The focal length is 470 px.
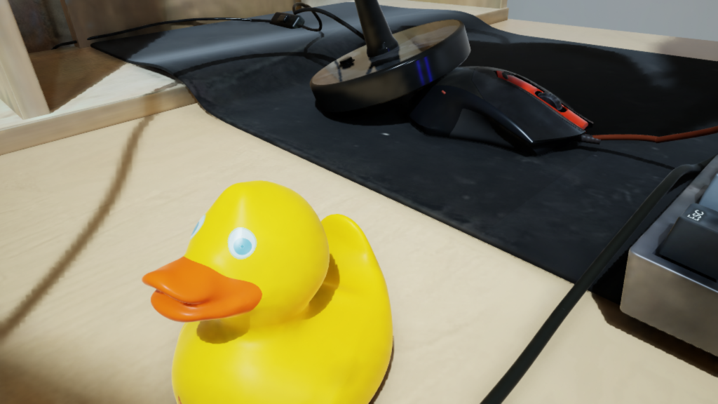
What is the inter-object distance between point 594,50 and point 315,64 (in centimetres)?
29.8

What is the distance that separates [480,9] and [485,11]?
0.020 metres

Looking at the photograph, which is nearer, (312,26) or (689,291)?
(689,291)

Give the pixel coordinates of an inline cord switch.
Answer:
(289, 18)

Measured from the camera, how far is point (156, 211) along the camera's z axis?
9.48 inches

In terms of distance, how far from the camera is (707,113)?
330 mm

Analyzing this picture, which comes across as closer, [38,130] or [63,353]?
[63,353]

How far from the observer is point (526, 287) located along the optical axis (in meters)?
0.183

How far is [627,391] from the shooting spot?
14.1cm

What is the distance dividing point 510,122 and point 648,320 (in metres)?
0.148

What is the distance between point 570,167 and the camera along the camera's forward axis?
26.4 centimetres

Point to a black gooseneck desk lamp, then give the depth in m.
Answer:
(384, 72), 0.295 m

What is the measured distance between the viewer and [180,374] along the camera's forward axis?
12.4cm

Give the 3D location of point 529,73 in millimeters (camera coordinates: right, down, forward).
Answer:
(155, -118, 430)

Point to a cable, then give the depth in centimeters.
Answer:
(654,139), 25.1 centimeters

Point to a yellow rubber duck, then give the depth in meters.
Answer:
[320,325], 0.132 meters

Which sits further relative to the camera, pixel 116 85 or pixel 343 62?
pixel 116 85

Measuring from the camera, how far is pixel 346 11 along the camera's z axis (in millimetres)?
672

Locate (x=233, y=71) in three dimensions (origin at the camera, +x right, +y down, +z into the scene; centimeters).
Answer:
(-10.6, -11.0, 40.0)

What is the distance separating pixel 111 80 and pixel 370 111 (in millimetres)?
227

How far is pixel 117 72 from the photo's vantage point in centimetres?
42.3
